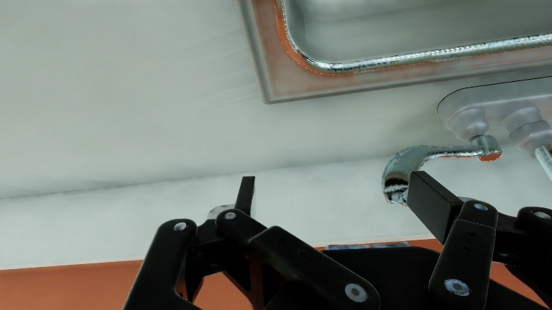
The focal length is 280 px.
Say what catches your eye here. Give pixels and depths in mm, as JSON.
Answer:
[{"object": "faucet handle", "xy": [399, 178], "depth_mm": 230}]

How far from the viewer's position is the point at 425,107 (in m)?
0.289

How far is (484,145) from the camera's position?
0.799 feet

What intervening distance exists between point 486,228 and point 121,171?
0.395m

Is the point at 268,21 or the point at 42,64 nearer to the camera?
the point at 268,21

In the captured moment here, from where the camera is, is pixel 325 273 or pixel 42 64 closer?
pixel 325 273

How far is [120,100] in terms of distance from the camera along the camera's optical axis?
0.269 m

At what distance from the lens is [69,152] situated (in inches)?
13.29

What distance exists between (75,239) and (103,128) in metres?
0.175

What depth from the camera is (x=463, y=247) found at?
0.272ft

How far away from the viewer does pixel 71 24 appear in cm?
20.5

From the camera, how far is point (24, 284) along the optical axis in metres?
0.364

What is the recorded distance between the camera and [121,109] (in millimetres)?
279

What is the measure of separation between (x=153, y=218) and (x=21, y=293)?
0.186 meters

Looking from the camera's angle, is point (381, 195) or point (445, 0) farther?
point (381, 195)

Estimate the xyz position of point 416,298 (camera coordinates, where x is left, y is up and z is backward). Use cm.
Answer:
(-3.7, -3.8, -7.5)

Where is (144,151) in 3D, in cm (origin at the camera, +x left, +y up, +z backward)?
(15.7, 0.5, -34.0)

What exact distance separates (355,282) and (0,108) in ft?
1.177
